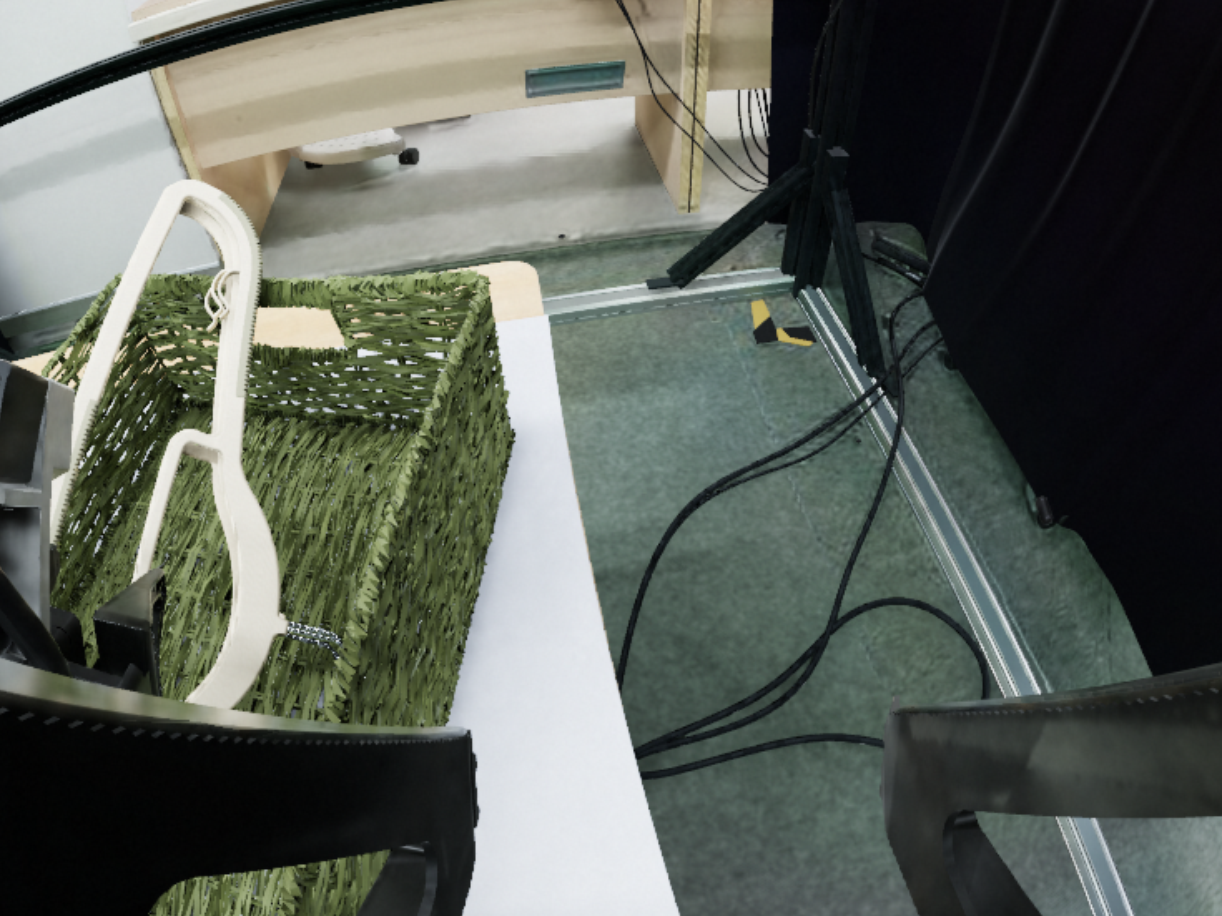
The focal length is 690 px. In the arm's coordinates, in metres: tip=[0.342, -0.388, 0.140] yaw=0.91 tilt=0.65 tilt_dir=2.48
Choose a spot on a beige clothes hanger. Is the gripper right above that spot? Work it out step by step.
Beige clothes hanger: at (240, 680)
Where the gripper would land: (655, 867)
Offset right in the image ~ -0.186 m
Offset up in the image ~ 0.057 m
Image right, in the arm's axes = (cos(yaw), sin(yaw)) = (cos(0.91), sin(0.91)) = (0.614, 0.790)
Image up, in the arm's axes = (-sin(yaw), cos(yaw)) = (-0.790, 0.614)
Move = offset right * image right + offset up * image up = -0.186 * (0.614, 0.790) + 0.057 * (-0.790, 0.614) = (-0.159, -0.112) m
New position = tip + move = (0.342, -0.388) + (-0.159, -0.112) = (0.183, -0.500) m
Distance to move = sqrt((-0.159)**2 + (-0.112)**2) = 0.194 m
Lined up (within 0.02 m)? 0.194 >= 0.02, so no
